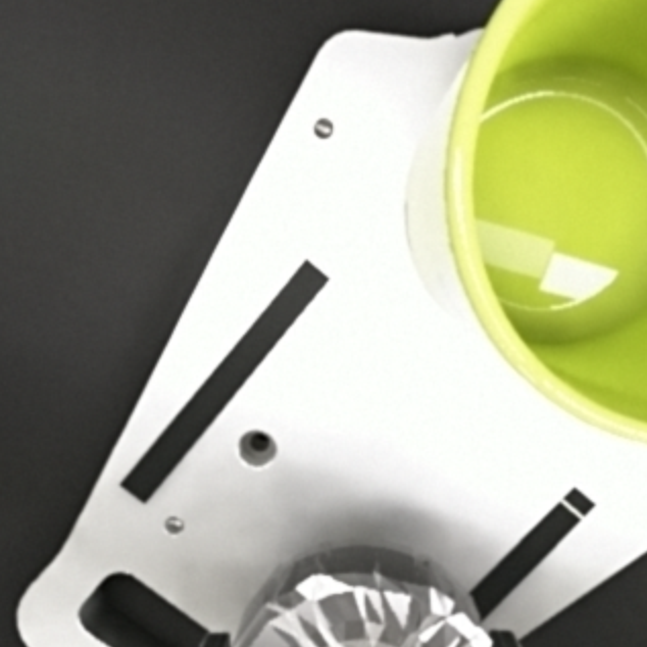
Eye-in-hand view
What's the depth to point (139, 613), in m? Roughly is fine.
0.23m.
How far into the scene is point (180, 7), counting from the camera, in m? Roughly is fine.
0.21m.
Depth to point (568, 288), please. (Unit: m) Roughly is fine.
0.18m.
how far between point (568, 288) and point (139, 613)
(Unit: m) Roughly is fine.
0.19m.
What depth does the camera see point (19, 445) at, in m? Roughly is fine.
0.22m.
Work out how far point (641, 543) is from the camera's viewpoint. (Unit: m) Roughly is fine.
0.20m.
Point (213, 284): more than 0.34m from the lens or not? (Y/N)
N.
